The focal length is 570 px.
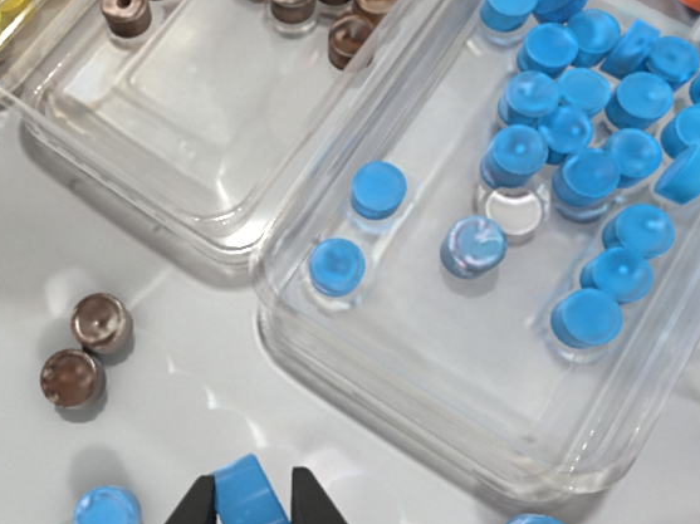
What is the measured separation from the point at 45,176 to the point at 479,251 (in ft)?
0.53

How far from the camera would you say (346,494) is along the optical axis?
0.18 m

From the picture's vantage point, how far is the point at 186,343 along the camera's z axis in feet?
0.64

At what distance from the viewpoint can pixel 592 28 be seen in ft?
0.78

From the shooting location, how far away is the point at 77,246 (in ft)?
0.66

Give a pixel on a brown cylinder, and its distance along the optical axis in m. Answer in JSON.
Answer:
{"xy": [118, 13], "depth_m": 0.220}

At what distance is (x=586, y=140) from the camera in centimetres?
22.1

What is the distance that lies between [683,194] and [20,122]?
0.789 ft

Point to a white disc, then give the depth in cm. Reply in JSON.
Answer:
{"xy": [524, 211], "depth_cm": 21.6}

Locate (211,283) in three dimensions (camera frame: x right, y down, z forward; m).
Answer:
(-0.051, 0.008, 0.202)

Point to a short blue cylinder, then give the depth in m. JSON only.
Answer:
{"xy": [250, 494], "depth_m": 0.103}

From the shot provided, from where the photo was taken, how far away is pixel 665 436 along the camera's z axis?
203 millimetres

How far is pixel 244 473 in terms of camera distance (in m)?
0.11

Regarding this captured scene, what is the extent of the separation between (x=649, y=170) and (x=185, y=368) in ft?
0.56

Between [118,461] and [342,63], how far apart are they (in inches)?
6.54

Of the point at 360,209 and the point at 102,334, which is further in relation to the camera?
the point at 360,209

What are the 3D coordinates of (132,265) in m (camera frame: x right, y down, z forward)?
(-0.081, 0.002, 0.201)

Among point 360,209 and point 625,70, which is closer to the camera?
point 360,209

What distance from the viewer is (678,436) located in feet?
0.67
